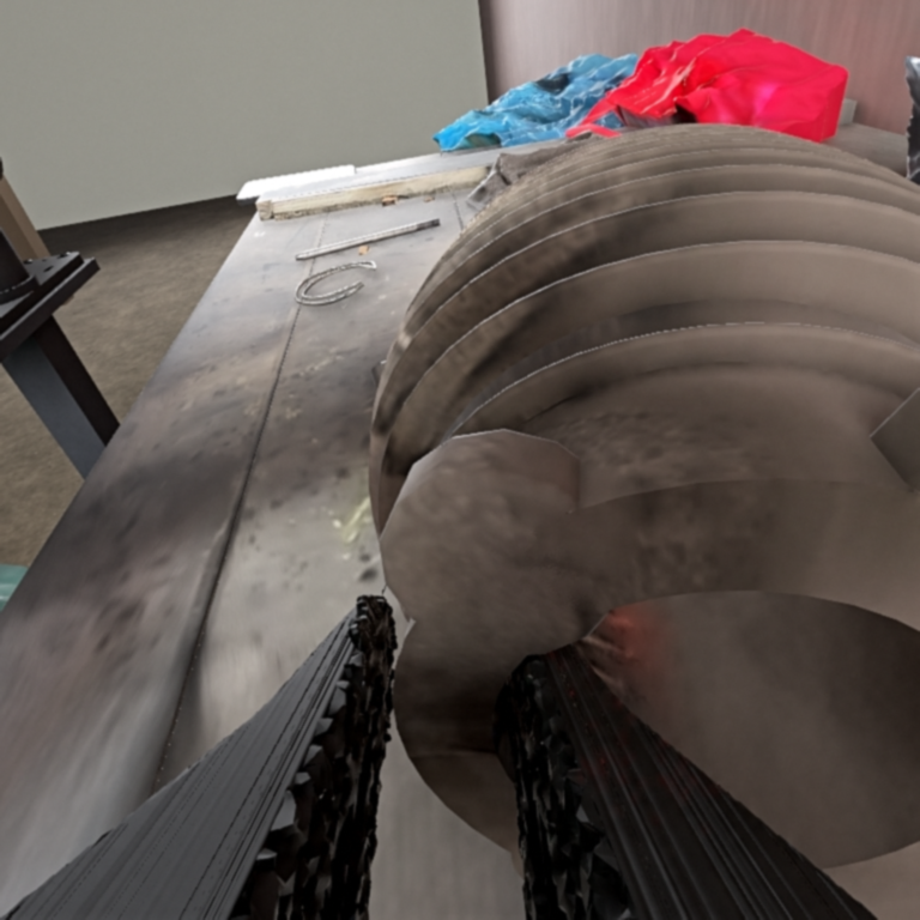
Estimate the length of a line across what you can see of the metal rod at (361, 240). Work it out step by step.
Physical size ≈ 12.9 cm
Edges: (295, 258), (439, 221)
Size in pixels = √((439 - 295)² + (258 - 221)²) = 149 px
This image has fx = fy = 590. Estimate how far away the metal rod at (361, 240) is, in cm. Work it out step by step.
Depth = focal length × physical size / size in pixels = 590 × 12.9 / 149 = 51.1 cm
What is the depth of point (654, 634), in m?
0.131
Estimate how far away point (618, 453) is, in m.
0.064
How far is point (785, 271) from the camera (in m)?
0.076
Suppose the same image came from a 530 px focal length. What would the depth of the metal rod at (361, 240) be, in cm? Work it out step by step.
Depth = focal length × physical size / size in pixels = 530 × 12.9 / 149 = 45.9 cm
